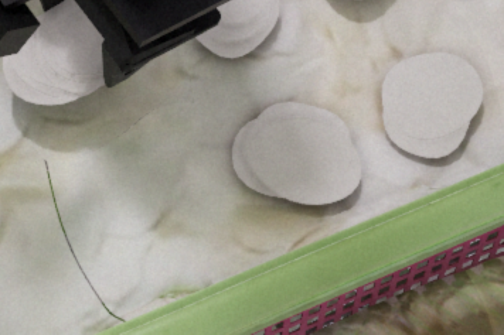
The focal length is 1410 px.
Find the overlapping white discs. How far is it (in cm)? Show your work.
Pixel: (302, 161)
Endpoints: (235, 137), (360, 167)
Apparent size = √((360 - 235)² + (167 - 137)²) = 129 px
Actual size ≈ 7.5 cm
Depth = focal length × actual size / apparent size = 1410 × 7.5 / 129 = 82.0 cm
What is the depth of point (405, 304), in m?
0.777
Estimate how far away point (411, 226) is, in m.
0.658
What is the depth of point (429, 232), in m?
0.657
